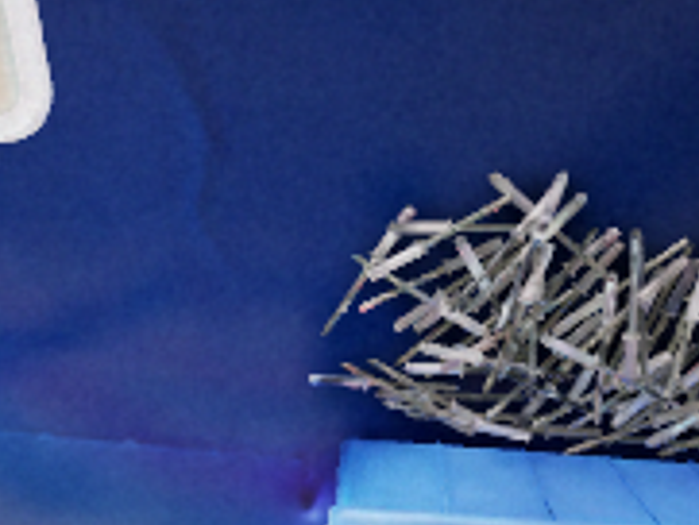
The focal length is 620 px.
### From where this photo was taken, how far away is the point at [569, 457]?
7.4 inches from the camera.

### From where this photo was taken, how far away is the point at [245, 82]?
7.1 inches from the camera.

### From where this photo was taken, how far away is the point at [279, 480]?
7.8 inches from the camera.

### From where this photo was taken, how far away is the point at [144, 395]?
7.7 inches from the camera.

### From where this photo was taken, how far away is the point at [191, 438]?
7.8 inches from the camera.

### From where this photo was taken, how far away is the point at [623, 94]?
6.9 inches from the camera.

